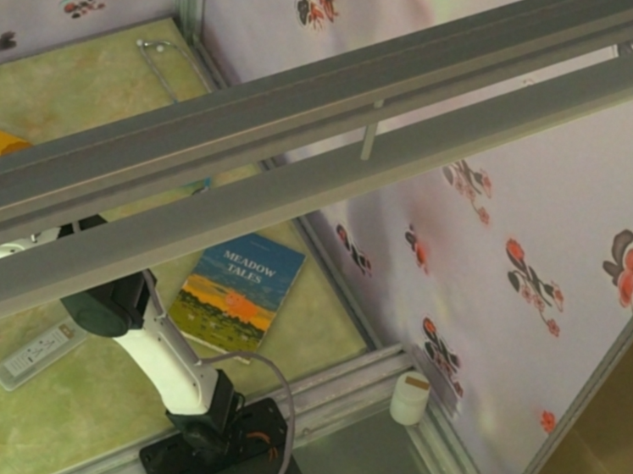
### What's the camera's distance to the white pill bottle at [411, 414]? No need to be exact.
Roughly 1.6 m.

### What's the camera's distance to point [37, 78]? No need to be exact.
Roughly 1.9 m.

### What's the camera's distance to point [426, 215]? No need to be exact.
Roughly 1.5 m.

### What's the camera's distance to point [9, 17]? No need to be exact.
Roughly 1.8 m.

